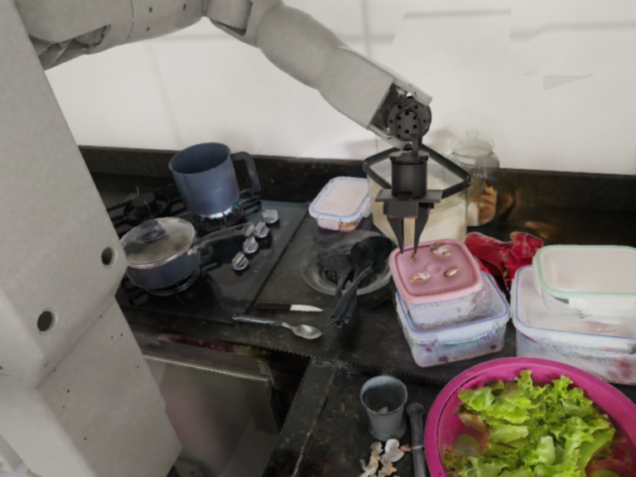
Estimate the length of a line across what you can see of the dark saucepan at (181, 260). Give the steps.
Actual size ~ 28.1 cm
Edge pixels: (134, 283), (254, 226)
Apparent size = sqrt((254 - 134)**2 + (283 - 226)**2) = 133 px
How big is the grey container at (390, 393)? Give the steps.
Actual size ~ 10.9 cm
Edge pixels: (383, 375), (383, 443)
Apparent size = 443 - 375 = 68 px
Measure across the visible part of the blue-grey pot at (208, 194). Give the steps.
Actual size ~ 19.2 cm
Edge pixels: (178, 189), (253, 160)
Apparent size = sqrt((253 - 178)**2 + (189 - 160)**2) = 80 px
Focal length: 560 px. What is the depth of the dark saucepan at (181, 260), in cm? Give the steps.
Distance = focal length * actual size / apparent size = 560 * 28.1 / 133 = 118.3 cm
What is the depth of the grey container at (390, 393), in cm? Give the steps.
Distance = focal length * actual size / apparent size = 560 * 10.9 / 68 = 89.8 cm
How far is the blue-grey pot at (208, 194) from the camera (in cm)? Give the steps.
Distance = focal length * actual size / apparent size = 560 * 19.2 / 80 = 134.4 cm
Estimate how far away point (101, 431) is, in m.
0.853
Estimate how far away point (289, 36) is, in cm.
93.9
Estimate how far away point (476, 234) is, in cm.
116.9
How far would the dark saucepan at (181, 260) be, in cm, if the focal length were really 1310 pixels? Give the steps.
Distance = focal length * actual size / apparent size = 1310 * 28.1 / 133 = 276.8 cm
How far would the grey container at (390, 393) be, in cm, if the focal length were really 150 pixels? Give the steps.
Distance = focal length * actual size / apparent size = 150 * 10.9 / 68 = 24.0 cm
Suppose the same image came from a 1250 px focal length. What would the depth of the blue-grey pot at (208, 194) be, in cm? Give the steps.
Distance = focal length * actual size / apparent size = 1250 * 19.2 / 80 = 300.0 cm
